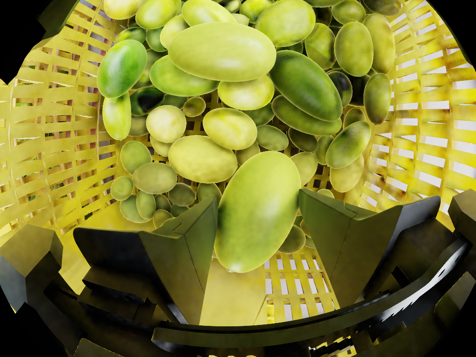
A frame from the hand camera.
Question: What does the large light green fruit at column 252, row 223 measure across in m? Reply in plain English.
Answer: About 0.046 m.

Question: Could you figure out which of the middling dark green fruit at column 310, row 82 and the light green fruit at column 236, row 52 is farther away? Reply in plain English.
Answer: The middling dark green fruit is further away.

